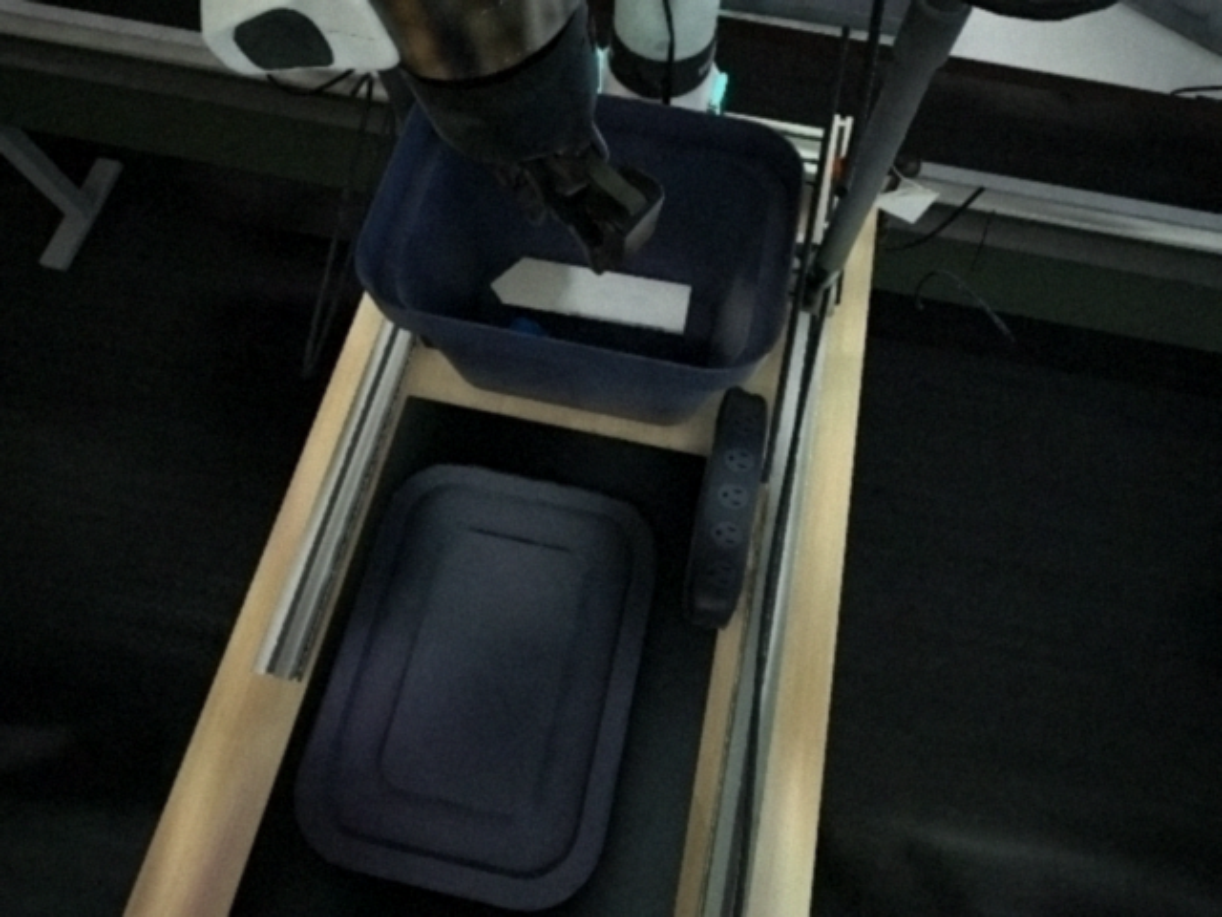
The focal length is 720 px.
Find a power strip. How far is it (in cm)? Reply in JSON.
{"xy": [734, 449], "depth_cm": 73.9}
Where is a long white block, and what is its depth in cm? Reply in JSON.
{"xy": [568, 281], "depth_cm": 88.4}
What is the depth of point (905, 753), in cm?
140.7
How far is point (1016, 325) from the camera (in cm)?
173.9
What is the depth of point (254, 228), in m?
1.783
